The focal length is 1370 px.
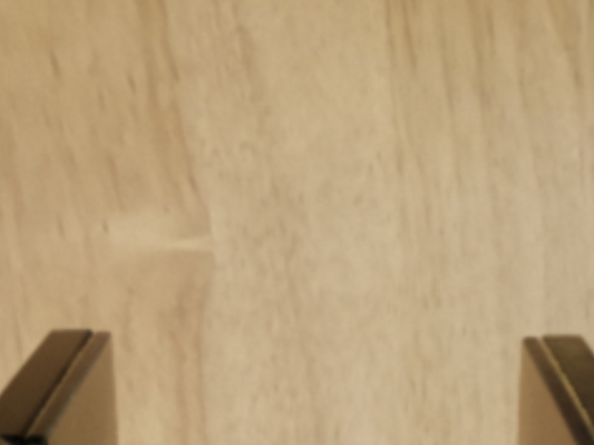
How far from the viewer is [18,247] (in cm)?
34.7

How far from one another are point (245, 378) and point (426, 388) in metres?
0.050

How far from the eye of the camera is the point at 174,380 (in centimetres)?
35.9

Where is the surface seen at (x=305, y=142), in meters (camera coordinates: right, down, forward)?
(0.002, -0.021, 0.355)

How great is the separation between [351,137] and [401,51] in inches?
1.02

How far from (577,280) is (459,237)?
0.120 ft

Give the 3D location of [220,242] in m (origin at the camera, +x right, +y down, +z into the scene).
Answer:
(-0.020, 0.005, 0.355)

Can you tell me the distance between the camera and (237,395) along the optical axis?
36.3cm

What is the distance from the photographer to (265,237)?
0.357 meters

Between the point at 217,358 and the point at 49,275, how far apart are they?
0.049m

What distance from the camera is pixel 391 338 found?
0.367 metres

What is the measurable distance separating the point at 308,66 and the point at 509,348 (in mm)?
96

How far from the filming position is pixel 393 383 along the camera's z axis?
0.370 meters

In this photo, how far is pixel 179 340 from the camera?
14.08 inches

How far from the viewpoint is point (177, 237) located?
35.3 centimetres

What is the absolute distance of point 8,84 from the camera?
340mm

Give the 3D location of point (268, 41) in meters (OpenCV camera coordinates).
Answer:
(-0.007, -0.046, 0.349)

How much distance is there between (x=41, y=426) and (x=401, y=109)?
24.5cm
